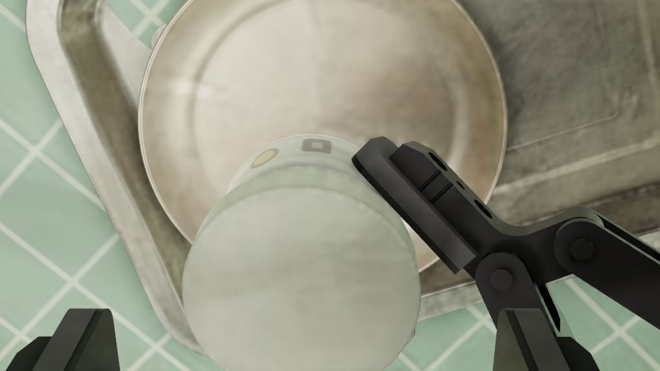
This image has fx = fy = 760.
lens-to-pixel x=51, y=62 distance: 10.9 inches
pixel x=421, y=110 camera distance: 11.6 inches
pixel x=51, y=62 ↔ pixel x=577, y=82 distance: 7.7 inches
pixel x=292, y=335 or pixel x=534, y=336 in front: Pixel x=534, y=336
